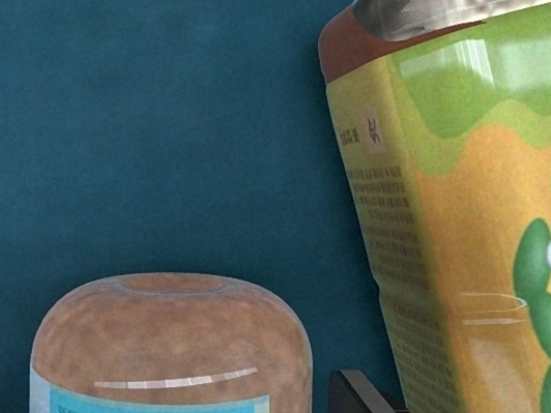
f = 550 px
Operator: How far into the scene is the spot at (523, 387), counting from the camera? Give it in cm. Return JSON.
Robot: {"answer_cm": 13.5}
Operator: Tell me how far into the scene the spot at (447, 144) sits, measured from the camera. Give it in cm. Return JSON.
Robot: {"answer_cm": 13.0}
Operator: how far away is the spot at (30, 169) from the camera in this shot
Give it in cm. Return JSON.
Robot: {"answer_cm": 15.7}
Operator: From this vantage point, how far off is the spot at (151, 405)? Give it in cm. Return JSON.
Robot: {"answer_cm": 10.1}
